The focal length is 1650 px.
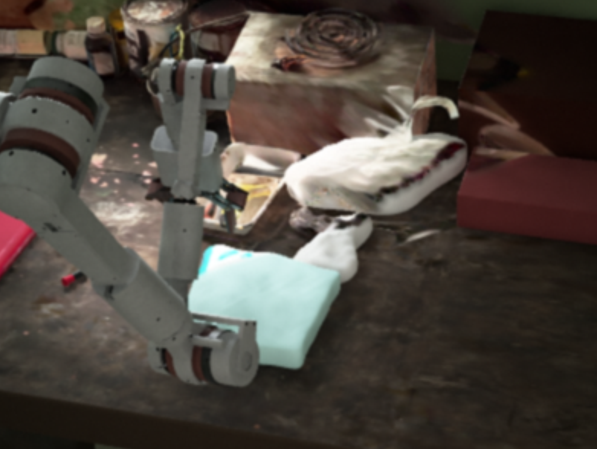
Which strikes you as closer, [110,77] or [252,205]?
[252,205]

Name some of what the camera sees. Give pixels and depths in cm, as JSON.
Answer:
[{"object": "red box", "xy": [535, 191], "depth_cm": 245.9}, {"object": "white plastic bag", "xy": [394, 176], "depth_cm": 249.9}, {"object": "heating coil", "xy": [335, 11], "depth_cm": 270.4}]

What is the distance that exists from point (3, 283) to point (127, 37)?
56.9 centimetres

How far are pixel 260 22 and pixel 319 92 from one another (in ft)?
0.672

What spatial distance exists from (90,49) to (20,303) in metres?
0.597

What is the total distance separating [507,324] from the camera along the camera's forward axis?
2.309 m

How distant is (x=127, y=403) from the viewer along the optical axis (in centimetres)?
221.1

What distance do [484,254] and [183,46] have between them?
2.262 ft

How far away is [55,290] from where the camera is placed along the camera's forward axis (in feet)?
7.920

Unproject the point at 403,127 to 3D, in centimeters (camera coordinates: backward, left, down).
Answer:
(-257.7, -16.4, -15.1)

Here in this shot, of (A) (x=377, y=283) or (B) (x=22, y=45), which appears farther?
(B) (x=22, y=45)

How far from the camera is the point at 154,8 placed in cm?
279.2

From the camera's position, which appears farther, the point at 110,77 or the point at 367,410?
the point at 110,77

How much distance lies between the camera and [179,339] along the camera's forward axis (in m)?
2.008

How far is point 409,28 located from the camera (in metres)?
2.673

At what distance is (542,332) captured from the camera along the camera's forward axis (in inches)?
90.26

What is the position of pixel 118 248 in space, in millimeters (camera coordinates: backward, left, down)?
(-1904, 208, 27)

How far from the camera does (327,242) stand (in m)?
2.400
